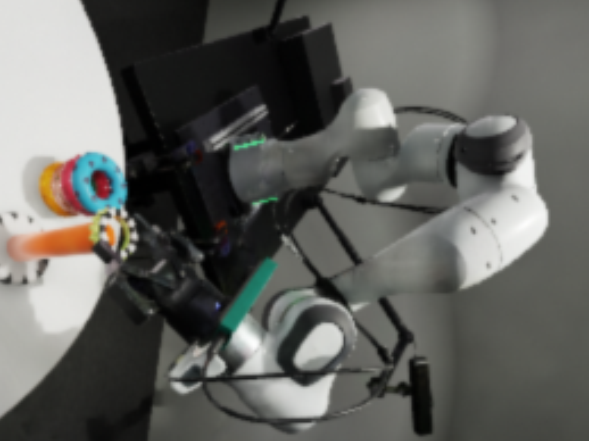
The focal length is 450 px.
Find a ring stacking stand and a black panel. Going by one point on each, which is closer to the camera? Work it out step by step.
Ring stacking stand: pixel (14, 248), depth: about 62.0 cm
Black panel: pixel (301, 53), depth: about 146.6 cm
Compare the depths: 62.0 < 146.6
Closer: ring stacking stand
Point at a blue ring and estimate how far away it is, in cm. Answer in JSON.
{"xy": [78, 180], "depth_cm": 65.1}
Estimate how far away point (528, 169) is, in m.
0.665
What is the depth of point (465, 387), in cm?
174.4
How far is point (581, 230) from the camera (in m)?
1.704
